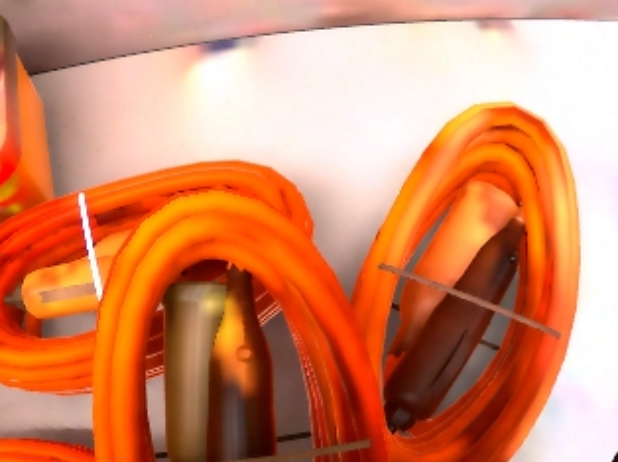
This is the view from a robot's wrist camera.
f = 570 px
Q: Am I right that point (252, 20) is closer to the camera than point (148, 193), or not?
A: Nope
Q: I want to know how far point (54, 386) is from point (34, 6). Give it in inches.
A: 7.7
Q: At what distance from the camera does point (524, 368) appear? Give it in inches.
A: 6.9
Q: Find the distance between point (369, 282) and the camera. Give it in inches.
A: 7.3
